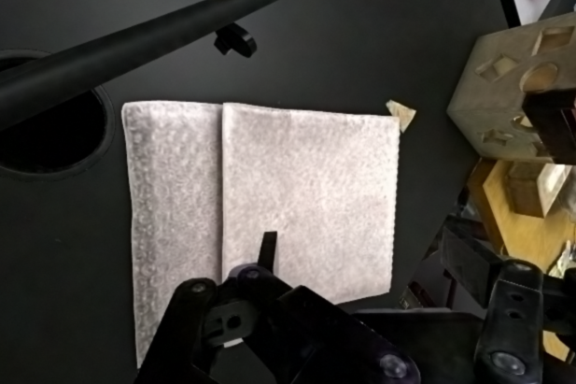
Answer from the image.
Which direction, up or down in its own view, must the hand go to point right at the box at pixel (530, 70)?
Up
How do I reposition the tool tip sideways and up or down so it's aimed at the surface at (44, 281)? Roughly is fine.
Left: 20 cm and down: 4 cm
Distance between end-effector fingertips and the surface at (201, 208)? Roughly is fine.
About 14 cm
From the fingertips, how far forward (along the gripper axis) is the box at pixel (530, 70)? Roughly is fine.
About 22 cm
